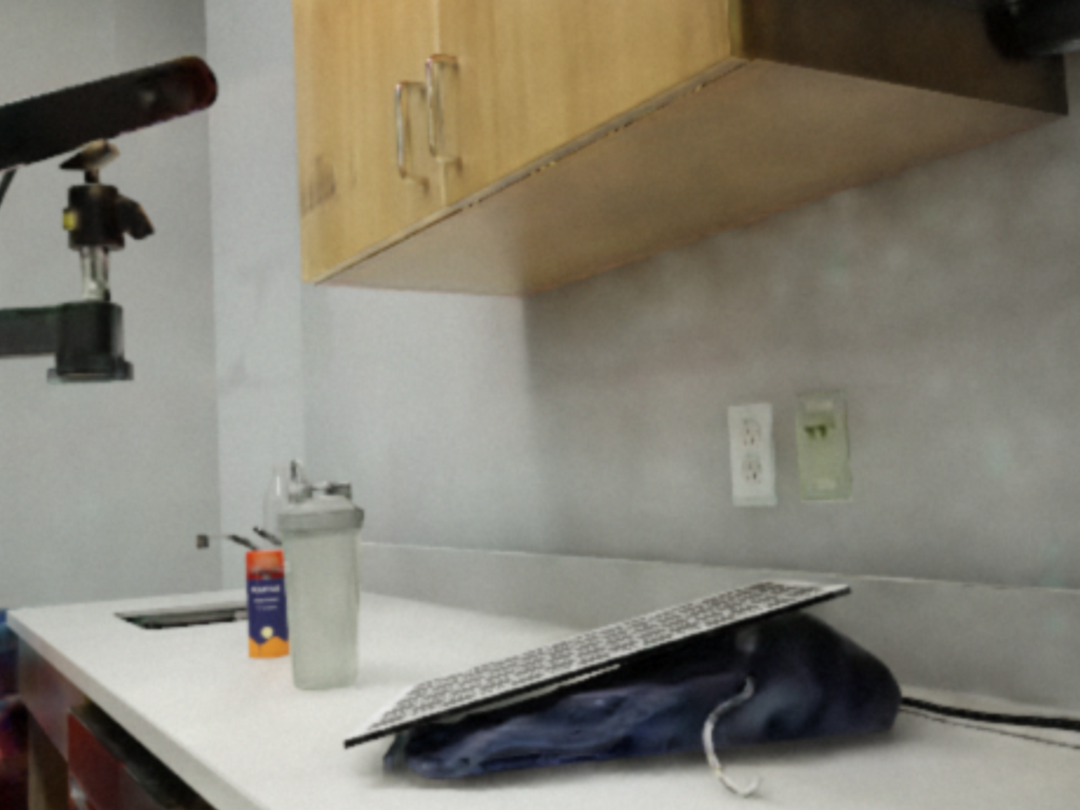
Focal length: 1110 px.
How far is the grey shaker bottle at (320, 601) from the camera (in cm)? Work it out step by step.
Real size ≈ 21.7 cm
Opposite edges: (320, 483), (320, 689)
Size in the image = 689 - 483 = 206 px
Depth = focal length · real size / size in the image = 1110 · 21.7 / 206 = 116.9 cm
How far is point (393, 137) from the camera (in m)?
1.246
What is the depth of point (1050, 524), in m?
0.938
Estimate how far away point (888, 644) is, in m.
1.063
